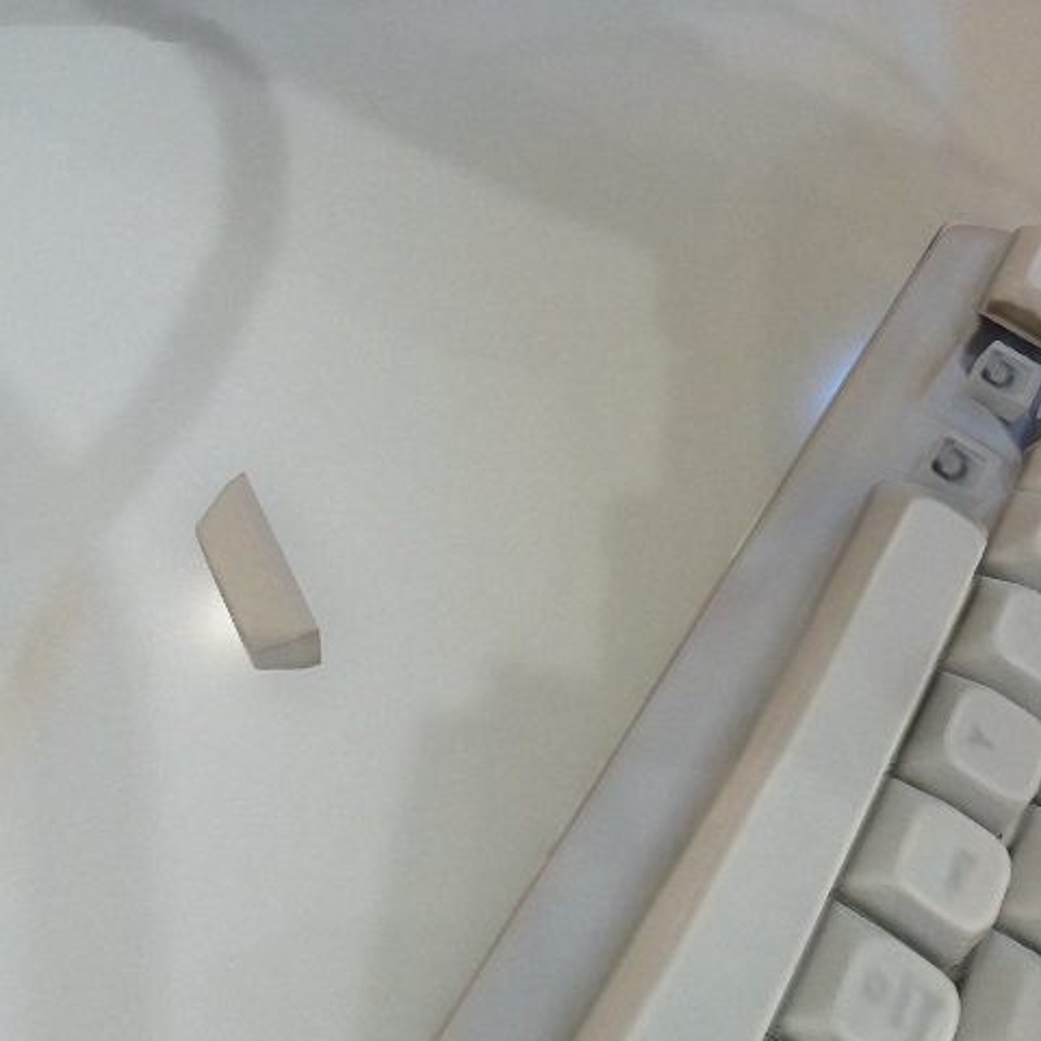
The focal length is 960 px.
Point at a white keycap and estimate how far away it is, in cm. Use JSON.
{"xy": [256, 614], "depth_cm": 11.8}
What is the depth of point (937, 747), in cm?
12.7
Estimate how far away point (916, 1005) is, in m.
0.111
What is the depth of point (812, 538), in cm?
15.3
